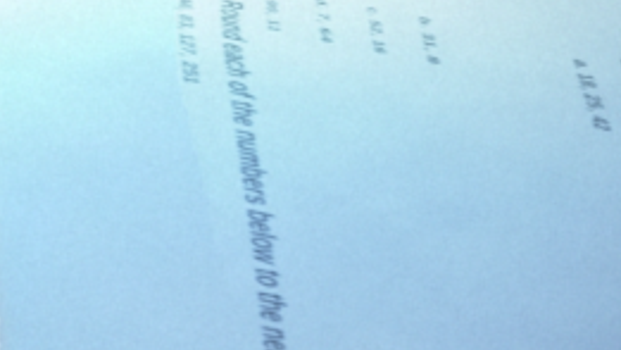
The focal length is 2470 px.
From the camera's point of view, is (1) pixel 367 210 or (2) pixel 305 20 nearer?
(1) pixel 367 210

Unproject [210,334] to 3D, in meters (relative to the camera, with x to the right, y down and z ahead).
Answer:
(-0.016, 0.025, 0.386)

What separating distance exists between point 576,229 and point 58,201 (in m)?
0.09

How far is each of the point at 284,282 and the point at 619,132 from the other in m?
0.07

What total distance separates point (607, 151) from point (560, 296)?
4.1 cm

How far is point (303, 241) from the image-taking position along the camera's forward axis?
15.95 inches

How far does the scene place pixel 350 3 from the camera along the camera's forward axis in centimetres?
46.0

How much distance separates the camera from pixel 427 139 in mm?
429

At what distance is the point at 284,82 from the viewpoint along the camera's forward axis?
43.7 centimetres

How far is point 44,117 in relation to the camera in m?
0.42

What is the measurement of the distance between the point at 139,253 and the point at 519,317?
0.204 feet

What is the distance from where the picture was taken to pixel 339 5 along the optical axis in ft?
1.51

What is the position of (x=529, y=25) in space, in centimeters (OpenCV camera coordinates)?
(4.1, -2.8, 46.0)

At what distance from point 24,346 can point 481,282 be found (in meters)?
0.07

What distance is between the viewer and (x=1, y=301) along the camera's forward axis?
389 millimetres

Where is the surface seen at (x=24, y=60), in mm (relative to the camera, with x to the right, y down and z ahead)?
(-51, -20, 436)

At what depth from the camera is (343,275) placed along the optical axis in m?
0.40

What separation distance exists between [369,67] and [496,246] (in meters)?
0.05

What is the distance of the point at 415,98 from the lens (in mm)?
438

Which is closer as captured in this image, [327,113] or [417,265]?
[417,265]
